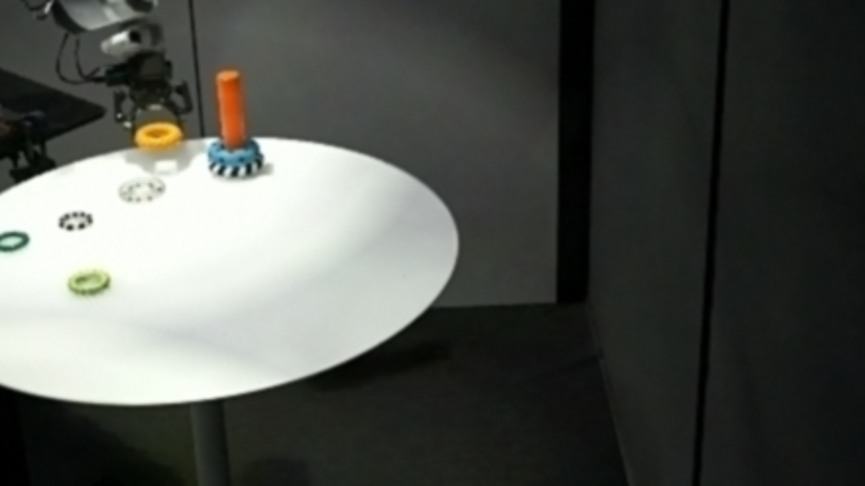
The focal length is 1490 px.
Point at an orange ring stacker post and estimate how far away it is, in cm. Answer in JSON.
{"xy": [227, 99], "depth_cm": 276.1}
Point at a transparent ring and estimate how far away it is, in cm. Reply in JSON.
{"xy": [142, 182], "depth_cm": 276.1}
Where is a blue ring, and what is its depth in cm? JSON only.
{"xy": [217, 148], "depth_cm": 279.9}
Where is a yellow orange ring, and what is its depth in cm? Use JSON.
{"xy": [172, 134], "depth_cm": 282.4}
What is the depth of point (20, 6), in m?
4.002
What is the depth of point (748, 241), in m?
2.359
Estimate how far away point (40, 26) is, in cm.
402.5
